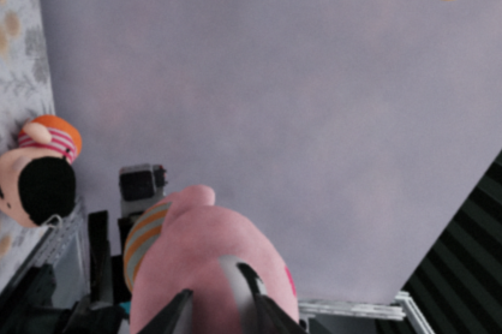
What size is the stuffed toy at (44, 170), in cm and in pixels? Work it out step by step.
Actual size ~ 15.7 cm
Edges: (12, 218), (74, 128)
Size in pixels = sqrt((74 - 12)**2 + (218 - 128)**2) = 109 px
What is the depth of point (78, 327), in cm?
41.6
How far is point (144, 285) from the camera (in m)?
0.136
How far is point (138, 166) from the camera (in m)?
0.373
